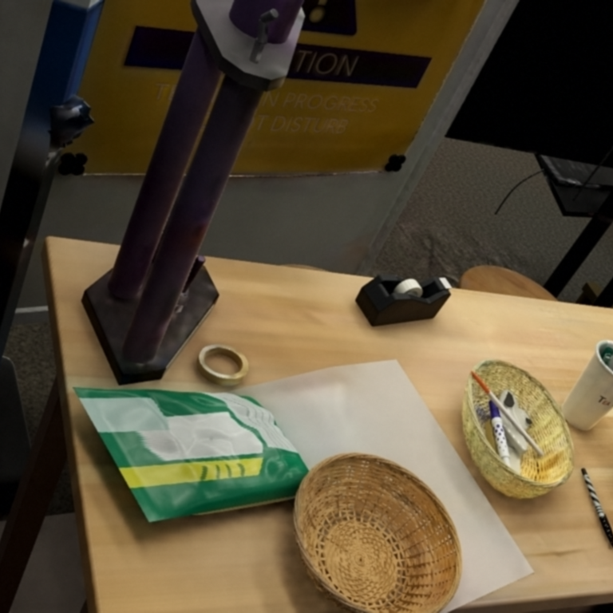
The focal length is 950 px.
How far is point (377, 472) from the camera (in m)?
1.17
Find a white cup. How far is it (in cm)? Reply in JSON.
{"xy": [592, 404], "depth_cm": 146.8}
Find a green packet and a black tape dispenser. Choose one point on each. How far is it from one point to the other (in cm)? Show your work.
Green packet: at (204, 436), depth ≈ 108.8 cm
Black tape dispenser: at (394, 298), depth ≈ 144.2 cm
Gap in the image plane ≈ 26.8 cm
Depth gap = 144.2 − 108.8 = 35.4 cm
Distance = √(gap in the image plane² + depth gap²) = √(26.8² + 35.4²) = 44.4 cm
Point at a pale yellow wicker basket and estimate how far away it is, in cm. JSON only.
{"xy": [477, 440], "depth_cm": 129.9}
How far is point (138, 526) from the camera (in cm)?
102.0
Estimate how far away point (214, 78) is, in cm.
104.6
